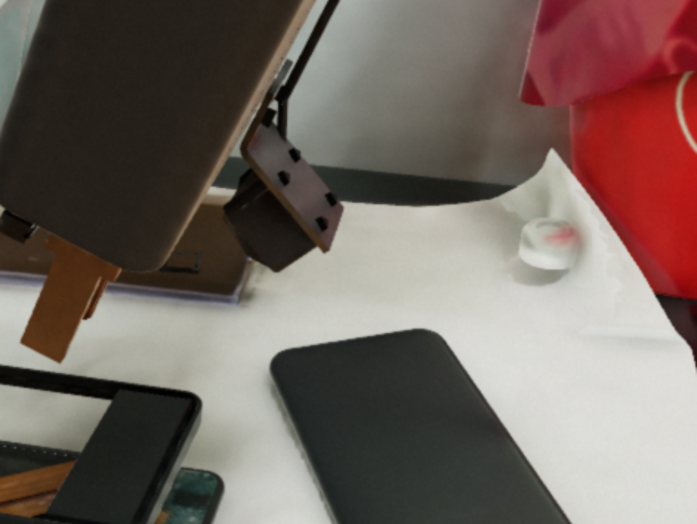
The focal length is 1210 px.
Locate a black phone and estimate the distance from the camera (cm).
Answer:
(406,467), 44.3 cm

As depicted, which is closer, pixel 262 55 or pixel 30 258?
pixel 262 55

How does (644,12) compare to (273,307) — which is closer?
(644,12)

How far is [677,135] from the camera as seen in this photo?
552mm

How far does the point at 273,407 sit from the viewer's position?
0.491 meters

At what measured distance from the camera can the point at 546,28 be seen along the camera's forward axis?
0.571 meters

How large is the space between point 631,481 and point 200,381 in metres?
0.177

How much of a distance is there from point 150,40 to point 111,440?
193 millimetres

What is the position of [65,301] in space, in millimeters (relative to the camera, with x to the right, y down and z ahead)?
(-79, 11, 333)

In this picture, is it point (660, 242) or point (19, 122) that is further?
point (660, 242)

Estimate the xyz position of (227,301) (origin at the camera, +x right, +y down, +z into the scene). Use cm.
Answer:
(-5.6, 1.8, 56.1)

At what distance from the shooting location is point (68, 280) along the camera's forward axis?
330mm

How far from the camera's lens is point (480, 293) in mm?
589

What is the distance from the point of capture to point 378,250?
2.047 ft

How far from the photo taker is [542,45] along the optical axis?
1.886ft

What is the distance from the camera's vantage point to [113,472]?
38.2cm

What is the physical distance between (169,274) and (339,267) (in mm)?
86
